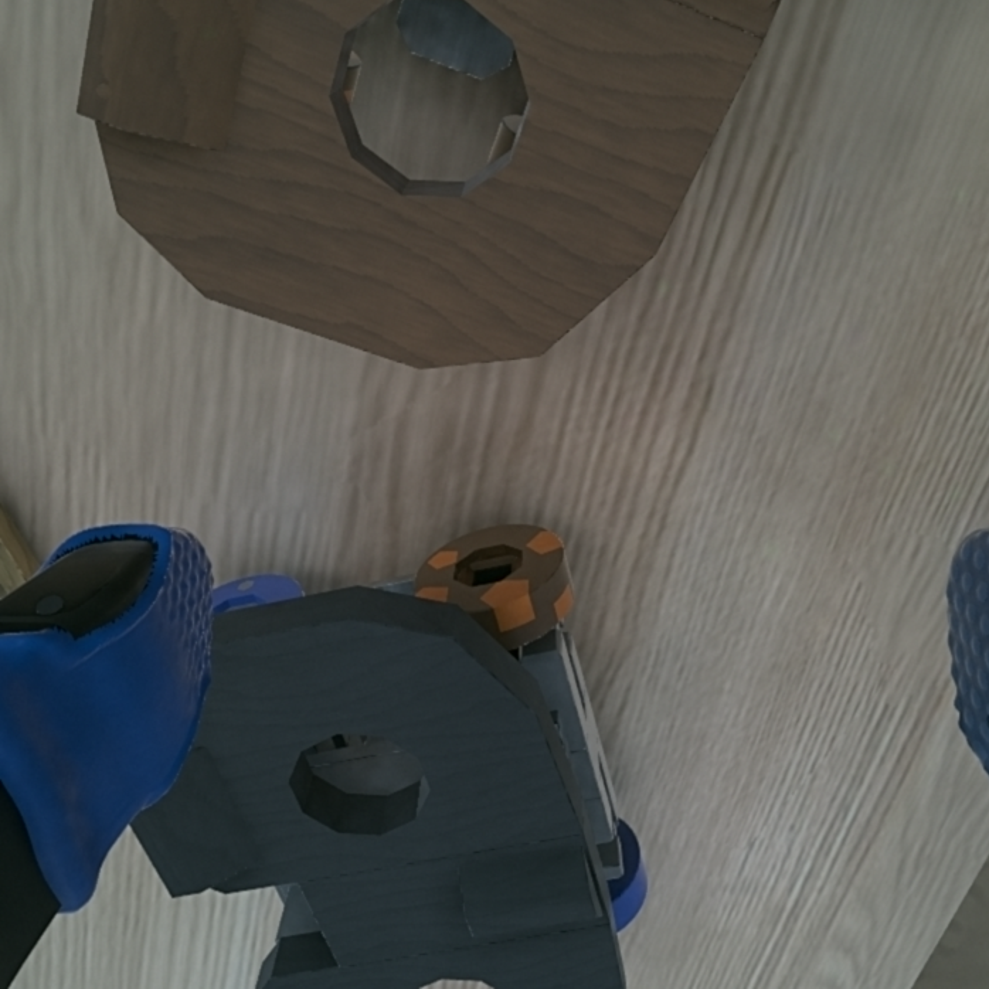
Question: How far past the fingertips, in the pointing direction, is the surface at (651, 560), in inches?
Answer: around 3.4 inches

Question: What is the lateral distance, with direction, from the gripper tips to the surface at (651, 560), in inches?
Answer: right by 0.9 inches

Question: How far am I from the surface at (720, 855), measured at the fingertips, in inches?
Answer: around 8.2 inches

Question: Would you say the surface at (197, 114) is less than 1.9 inches from the gripper's fingertips?
Answer: no

